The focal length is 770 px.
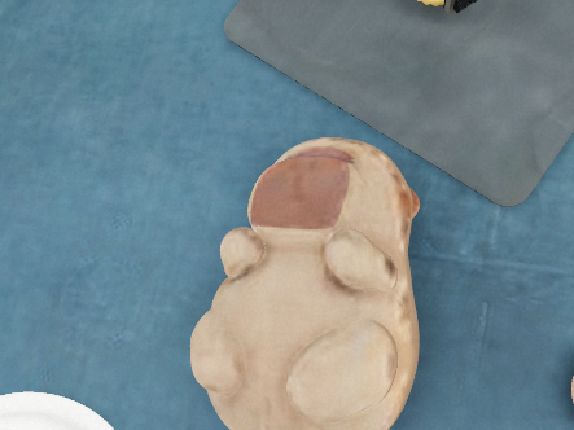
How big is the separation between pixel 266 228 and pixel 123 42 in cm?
28.2

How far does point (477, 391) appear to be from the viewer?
21.91 inches

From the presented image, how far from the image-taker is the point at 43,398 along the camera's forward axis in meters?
0.591

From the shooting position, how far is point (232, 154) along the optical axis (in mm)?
632

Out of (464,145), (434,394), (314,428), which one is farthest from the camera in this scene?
(464,145)

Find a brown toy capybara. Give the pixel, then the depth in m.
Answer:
(341,347), 0.434 m

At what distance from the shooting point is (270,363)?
45.7cm

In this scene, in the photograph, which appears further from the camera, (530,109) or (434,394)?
(530,109)

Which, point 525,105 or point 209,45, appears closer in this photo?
point 525,105

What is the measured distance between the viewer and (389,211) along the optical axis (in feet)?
1.655

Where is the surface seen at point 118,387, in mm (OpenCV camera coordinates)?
(-129, 133, 588)

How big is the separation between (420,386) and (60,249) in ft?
1.002

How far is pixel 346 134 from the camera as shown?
2.052ft

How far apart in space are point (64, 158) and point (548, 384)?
42.2cm

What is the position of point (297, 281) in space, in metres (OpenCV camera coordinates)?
(0.006, 0.041, 0.474)

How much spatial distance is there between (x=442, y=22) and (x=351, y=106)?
0.342ft

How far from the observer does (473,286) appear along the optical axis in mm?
578

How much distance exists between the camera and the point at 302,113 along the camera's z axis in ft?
2.085
